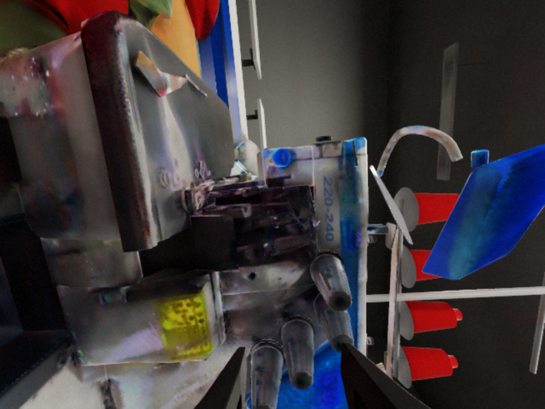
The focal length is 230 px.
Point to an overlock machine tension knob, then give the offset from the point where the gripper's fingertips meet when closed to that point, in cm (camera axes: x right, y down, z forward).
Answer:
(340,298), offset (3.2, -0.6, 4.3)

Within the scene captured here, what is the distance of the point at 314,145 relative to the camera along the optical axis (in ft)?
0.535

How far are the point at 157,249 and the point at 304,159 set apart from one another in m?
0.122

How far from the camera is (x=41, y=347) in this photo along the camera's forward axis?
0.156 m

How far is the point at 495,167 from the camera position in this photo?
0.488 feet

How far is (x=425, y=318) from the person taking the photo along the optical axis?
0.502 m

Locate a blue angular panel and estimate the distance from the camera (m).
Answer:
(461, 250), 0.185 m

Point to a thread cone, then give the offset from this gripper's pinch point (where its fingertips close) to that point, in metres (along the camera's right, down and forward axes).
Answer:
[427,357], offset (0.361, 0.300, 0.444)

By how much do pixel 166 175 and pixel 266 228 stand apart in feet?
0.251

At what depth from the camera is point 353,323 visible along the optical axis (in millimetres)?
196

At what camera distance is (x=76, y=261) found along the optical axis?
0.499 feet

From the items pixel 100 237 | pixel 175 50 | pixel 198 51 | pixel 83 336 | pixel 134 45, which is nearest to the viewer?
pixel 134 45

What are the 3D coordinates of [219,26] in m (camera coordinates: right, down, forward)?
(-0.134, -0.448, 0.571)

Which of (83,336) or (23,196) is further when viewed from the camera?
(83,336)

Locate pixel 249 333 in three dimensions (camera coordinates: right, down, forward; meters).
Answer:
(-0.018, 0.105, 0.183)

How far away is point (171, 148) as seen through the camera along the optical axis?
13.8cm

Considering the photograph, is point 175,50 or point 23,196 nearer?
point 23,196

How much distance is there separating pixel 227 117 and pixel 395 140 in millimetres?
195

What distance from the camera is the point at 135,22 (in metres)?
0.112

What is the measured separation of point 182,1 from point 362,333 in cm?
58.1
